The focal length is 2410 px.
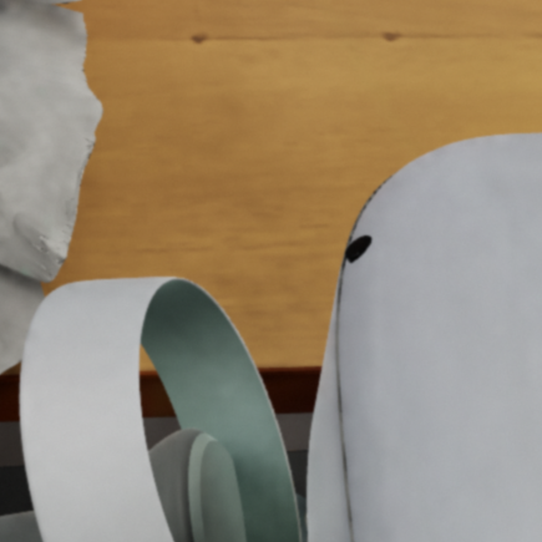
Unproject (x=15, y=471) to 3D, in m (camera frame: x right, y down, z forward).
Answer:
(-0.071, 0.055, 0.675)

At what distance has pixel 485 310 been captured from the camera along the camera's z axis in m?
0.426

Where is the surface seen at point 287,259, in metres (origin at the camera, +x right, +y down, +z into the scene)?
(0.005, -0.004, 0.756)

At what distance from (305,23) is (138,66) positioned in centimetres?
6.2

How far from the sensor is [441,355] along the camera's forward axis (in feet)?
1.376

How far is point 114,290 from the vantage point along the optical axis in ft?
1.705

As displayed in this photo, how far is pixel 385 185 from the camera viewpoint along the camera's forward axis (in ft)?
1.519

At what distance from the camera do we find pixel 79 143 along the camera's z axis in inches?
27.26

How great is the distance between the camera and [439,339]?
0.422 m

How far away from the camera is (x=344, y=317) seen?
1.433 ft

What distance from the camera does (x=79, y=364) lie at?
50.0 cm

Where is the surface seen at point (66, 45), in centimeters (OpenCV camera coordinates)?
(-6.1, -6.7, 72.2)

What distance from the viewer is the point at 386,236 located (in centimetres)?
44.4
